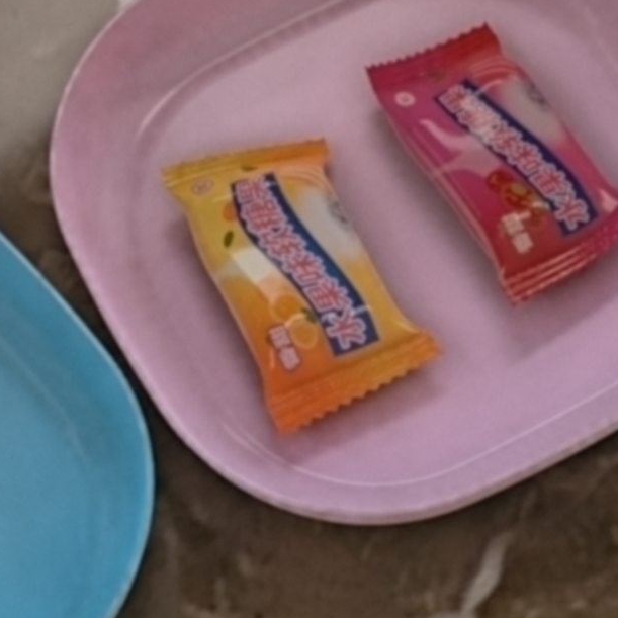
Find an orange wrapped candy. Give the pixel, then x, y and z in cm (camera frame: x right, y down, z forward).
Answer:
[328, 300], at (0.4, -0.2, 68.7)

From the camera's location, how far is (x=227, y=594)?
2.234ft

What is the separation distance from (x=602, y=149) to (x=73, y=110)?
10.9 cm

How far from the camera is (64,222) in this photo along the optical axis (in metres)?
0.691

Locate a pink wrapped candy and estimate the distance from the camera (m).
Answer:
(478, 151), 0.698 m

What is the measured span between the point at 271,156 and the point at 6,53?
0.066m

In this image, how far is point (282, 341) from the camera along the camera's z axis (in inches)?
26.96

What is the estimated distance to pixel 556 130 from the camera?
70.1 centimetres

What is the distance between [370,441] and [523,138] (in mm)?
69

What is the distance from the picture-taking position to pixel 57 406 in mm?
696

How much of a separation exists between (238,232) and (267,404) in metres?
0.036

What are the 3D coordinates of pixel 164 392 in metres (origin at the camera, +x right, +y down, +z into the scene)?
(-0.029, 0.017, 0.686)

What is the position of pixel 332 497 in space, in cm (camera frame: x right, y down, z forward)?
(0.5, 3.7, 68.3)

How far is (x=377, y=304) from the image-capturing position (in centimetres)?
68.9

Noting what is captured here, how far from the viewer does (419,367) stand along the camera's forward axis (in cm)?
69.5

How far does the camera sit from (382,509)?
0.660 meters
